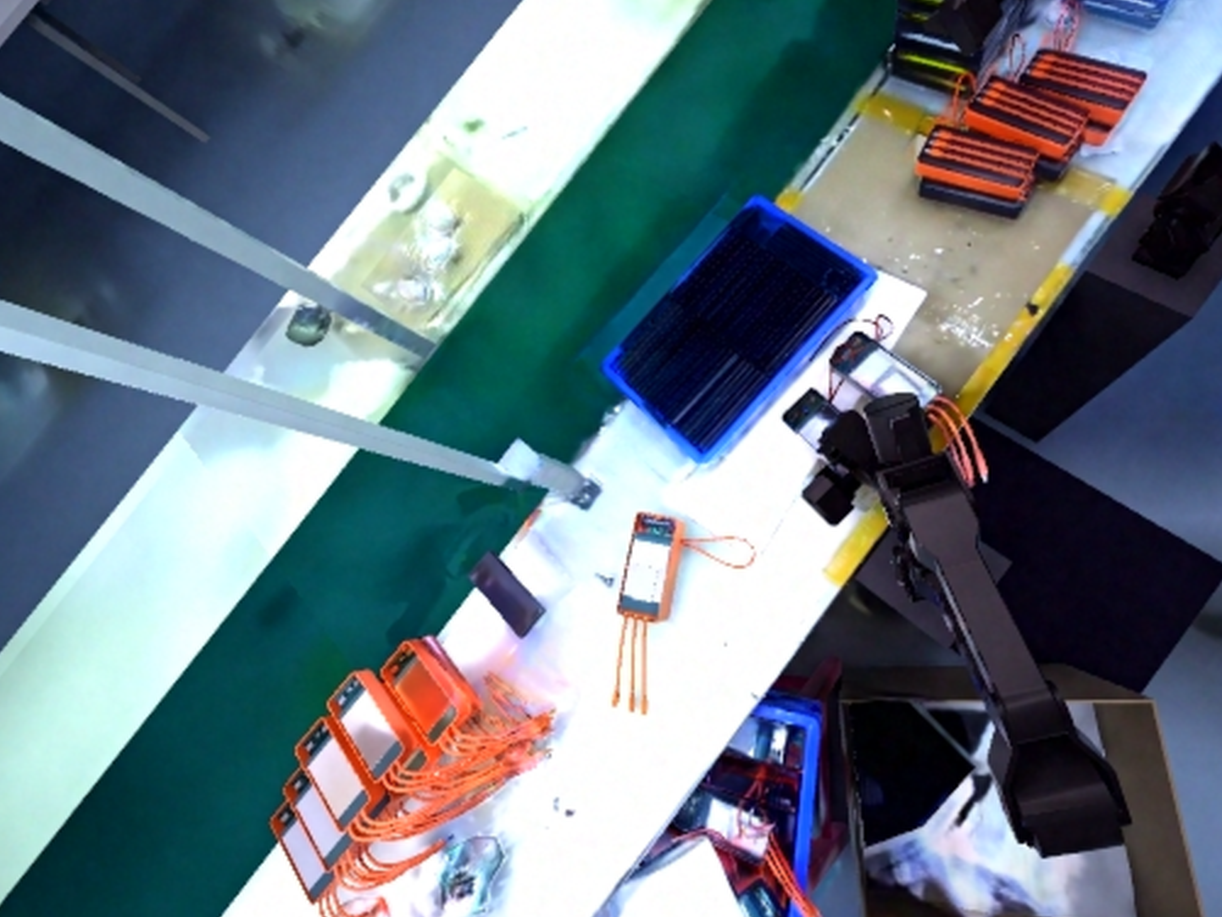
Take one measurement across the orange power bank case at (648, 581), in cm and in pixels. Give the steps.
Physical size ≈ 15.1 cm
Opposite edges: (641, 621), (661, 515)
Size in pixels = √((661 − 641)² + (621 − 515)²) = 108 px
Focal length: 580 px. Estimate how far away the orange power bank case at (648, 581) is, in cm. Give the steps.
Distance from the camera = focal length × physical size ÷ size in pixels = 580 × 15.1 ÷ 108 = 81.1 cm
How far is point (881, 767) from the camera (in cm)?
105.2
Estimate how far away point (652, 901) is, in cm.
87.6
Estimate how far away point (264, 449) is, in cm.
118.1
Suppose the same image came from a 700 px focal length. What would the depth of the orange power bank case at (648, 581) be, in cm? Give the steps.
Distance from the camera = focal length × physical size ÷ size in pixels = 700 × 15.1 ÷ 108 = 97.9 cm
